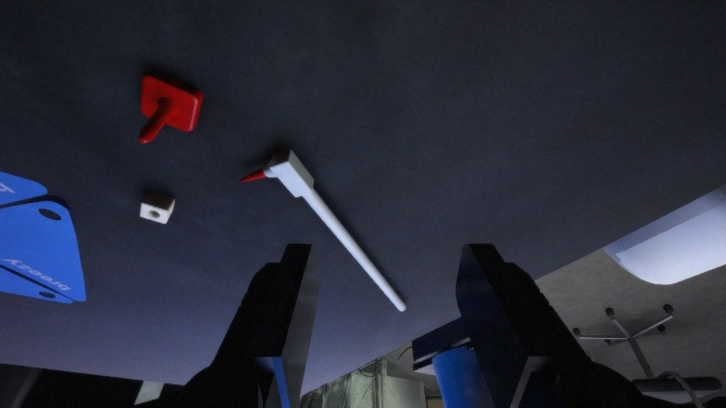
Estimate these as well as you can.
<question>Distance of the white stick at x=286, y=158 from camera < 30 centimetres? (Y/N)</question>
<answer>Y.</answer>
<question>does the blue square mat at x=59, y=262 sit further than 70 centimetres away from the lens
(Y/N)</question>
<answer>N.</answer>
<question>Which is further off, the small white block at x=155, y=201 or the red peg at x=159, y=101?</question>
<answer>The small white block.</answer>
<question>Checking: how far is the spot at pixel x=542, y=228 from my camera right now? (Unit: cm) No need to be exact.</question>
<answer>25 centimetres.</answer>
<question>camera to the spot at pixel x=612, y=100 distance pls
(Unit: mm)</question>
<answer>167 millimetres.</answer>
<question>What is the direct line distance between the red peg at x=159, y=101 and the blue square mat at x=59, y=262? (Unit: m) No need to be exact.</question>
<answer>0.24 metres.</answer>
